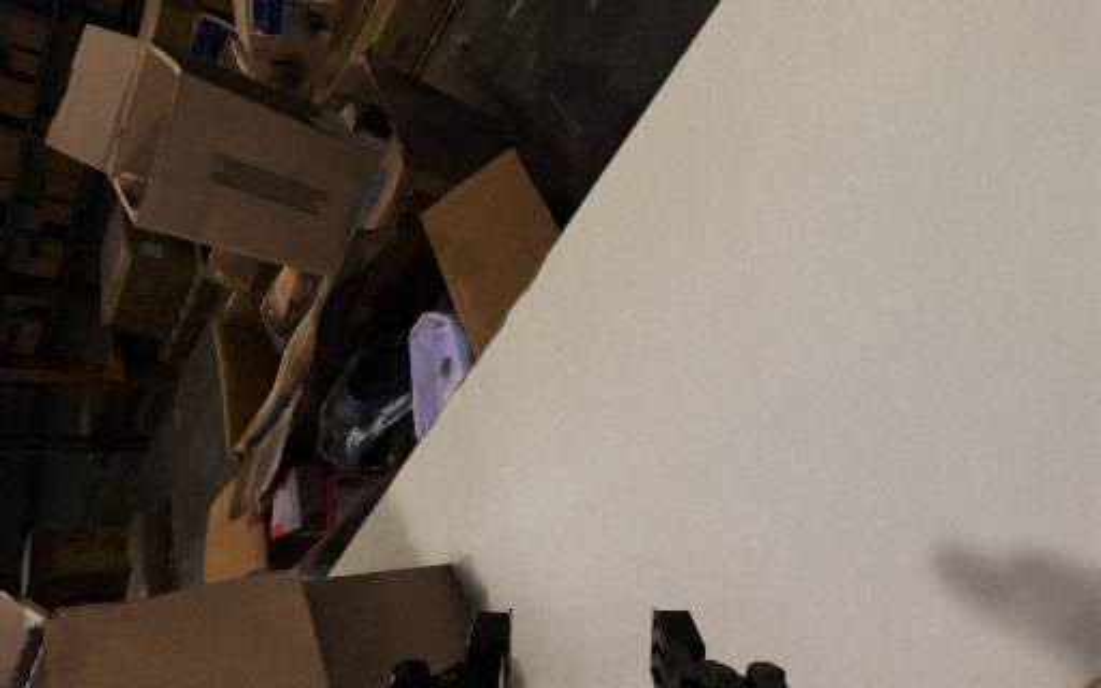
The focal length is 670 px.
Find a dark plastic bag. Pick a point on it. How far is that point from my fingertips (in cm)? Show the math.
Where the fingertips would meet: at (581, 639), depth: about 16.6 cm
Dark plastic bag: at (390, 388), depth: about 127.1 cm
Forward = object depth - fingertip depth = 127.1 - 16.6 = 110.5 cm
Right of the fingertips: about -31.3 cm
Down from the fingertips: about 1.1 cm
Total distance = sqrt(forward^2 + right^2 + down^2) = sqrt(110.5^2 + (-31.3)^2 + 1.1^2) = 114.9 cm
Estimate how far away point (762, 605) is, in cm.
35.6
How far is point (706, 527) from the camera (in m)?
0.386
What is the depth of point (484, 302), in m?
0.953
